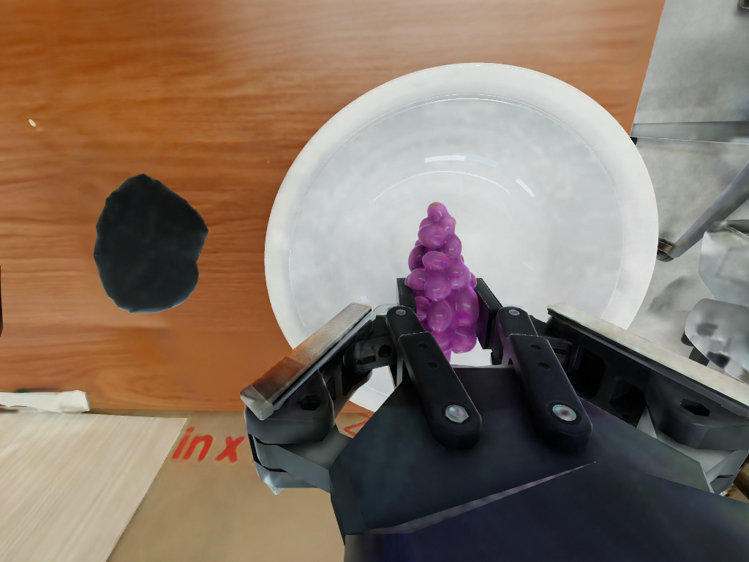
- What is the depth gap between the gripper fingertips and the masking tape at (61, 404), along the approach direction only?
- About 7.6 cm.
- The masking tape at (61, 404) on the left side of the tool? Return a boolean.
- True
